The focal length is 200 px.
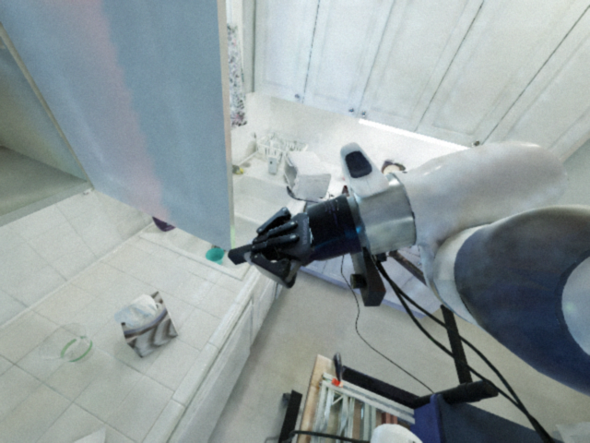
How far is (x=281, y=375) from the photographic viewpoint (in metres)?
1.411

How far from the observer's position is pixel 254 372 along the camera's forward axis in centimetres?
139.9

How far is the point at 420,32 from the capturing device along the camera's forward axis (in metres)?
1.038

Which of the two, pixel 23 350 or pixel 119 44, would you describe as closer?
pixel 119 44

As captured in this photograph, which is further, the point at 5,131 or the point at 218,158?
the point at 5,131

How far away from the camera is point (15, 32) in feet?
0.962

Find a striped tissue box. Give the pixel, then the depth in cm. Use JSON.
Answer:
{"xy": [160, 327], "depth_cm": 61.0}

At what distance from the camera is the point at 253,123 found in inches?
64.69

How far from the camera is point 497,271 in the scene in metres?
0.119

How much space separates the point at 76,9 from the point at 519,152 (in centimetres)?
49.0

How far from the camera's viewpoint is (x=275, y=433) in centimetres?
119.9

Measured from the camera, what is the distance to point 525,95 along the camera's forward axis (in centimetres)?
104.1

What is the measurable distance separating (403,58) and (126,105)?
1.376 m

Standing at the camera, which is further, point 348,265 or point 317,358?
point 348,265

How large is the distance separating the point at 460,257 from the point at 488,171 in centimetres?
9.2

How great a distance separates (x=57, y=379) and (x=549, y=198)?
3.548ft

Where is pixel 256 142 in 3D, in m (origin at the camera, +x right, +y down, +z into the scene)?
(-0.326, -0.671, 1.740)

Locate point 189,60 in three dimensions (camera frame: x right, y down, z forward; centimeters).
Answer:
(-11.3, -17.2, 21.8)
